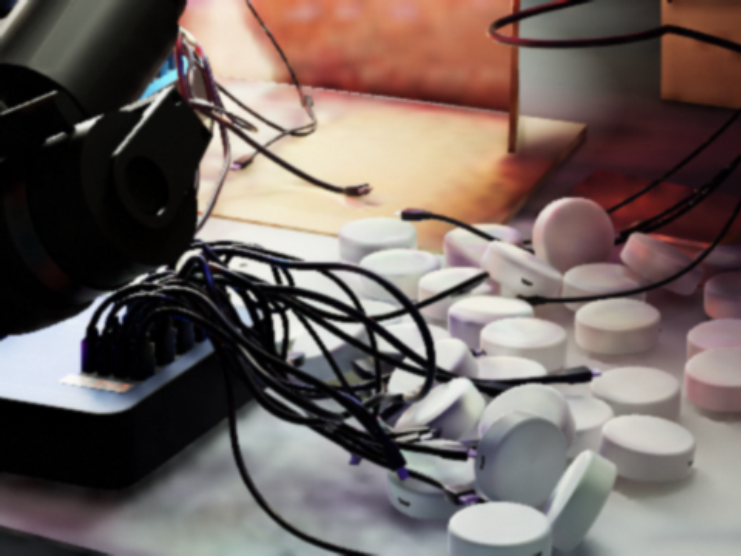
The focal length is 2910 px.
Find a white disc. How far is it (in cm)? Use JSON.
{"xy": [500, 255], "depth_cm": 171.2}
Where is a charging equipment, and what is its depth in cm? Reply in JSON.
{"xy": [142, 348], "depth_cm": 149.5}
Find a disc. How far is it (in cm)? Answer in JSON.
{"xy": [727, 295], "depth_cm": 169.1}
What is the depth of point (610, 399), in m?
1.550
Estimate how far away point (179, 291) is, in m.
1.484
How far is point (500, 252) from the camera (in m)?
1.714
